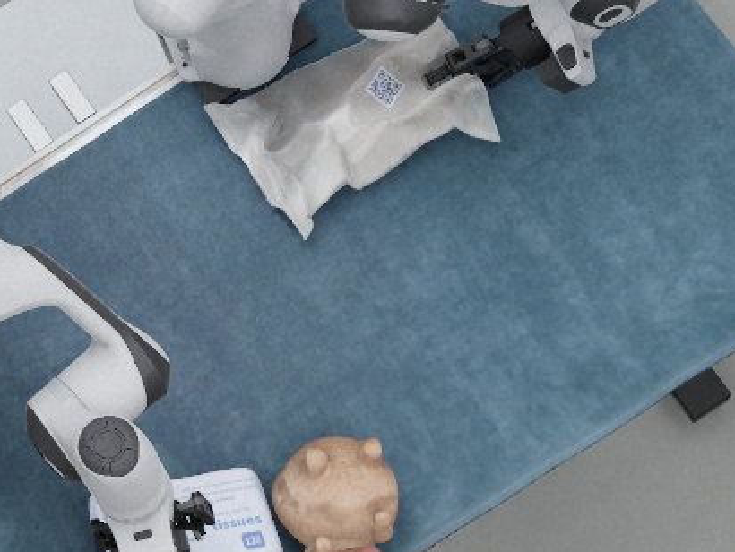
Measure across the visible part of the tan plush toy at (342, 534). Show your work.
Physical size ~ 12.5 cm
Opposite edges: (290, 534), (392, 534)
Size in the image = 392 - 290 = 102 px
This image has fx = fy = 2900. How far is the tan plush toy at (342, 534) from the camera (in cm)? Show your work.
Depth = focal length * physical size / size in the image = 2900 * 12.5 / 102 = 355.4 cm
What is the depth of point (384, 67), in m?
3.742
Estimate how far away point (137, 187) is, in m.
3.841
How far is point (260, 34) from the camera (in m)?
3.746
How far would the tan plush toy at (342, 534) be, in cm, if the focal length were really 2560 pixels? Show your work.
Depth = focal length * physical size / size in the image = 2560 * 12.5 / 102 = 313.7 cm
